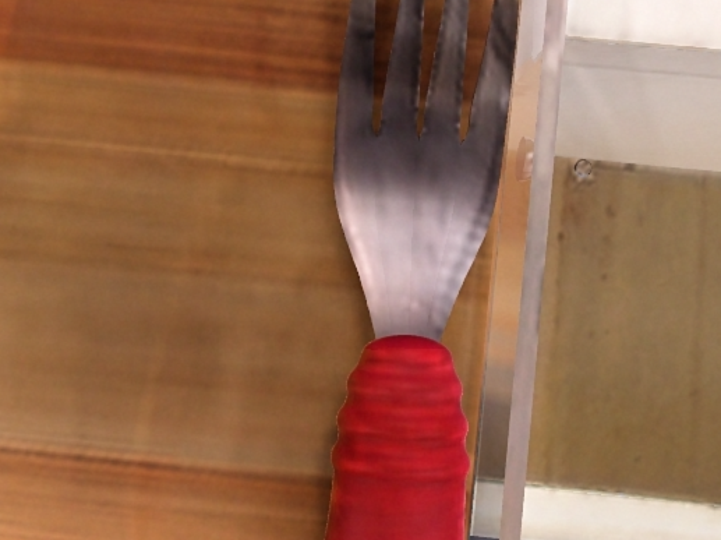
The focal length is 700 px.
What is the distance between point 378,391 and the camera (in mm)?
94

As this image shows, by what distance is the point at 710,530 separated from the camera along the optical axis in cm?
18.4

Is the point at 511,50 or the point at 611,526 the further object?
the point at 611,526

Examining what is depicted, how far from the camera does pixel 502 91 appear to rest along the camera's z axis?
10.3 centimetres

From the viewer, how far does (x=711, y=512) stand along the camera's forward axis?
18.4 cm

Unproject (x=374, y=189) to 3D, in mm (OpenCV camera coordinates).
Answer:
(2, -12, 104)

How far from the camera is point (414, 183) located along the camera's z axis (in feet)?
0.342

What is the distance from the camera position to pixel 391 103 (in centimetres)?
10.4

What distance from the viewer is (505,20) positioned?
0.100 metres

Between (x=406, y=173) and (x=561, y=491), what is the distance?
0.117 meters

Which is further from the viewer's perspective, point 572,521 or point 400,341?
point 572,521

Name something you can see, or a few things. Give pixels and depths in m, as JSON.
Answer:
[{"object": "white cupboard", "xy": [575, 521], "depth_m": 0.185}, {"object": "fork", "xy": [393, 498], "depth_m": 0.092}]

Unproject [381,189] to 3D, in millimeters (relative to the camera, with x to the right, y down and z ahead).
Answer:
(3, -12, 104)

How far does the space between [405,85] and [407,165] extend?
1.2 cm

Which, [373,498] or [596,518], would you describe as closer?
[373,498]

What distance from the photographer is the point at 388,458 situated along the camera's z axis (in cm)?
9.2

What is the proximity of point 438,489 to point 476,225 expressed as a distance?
37 millimetres
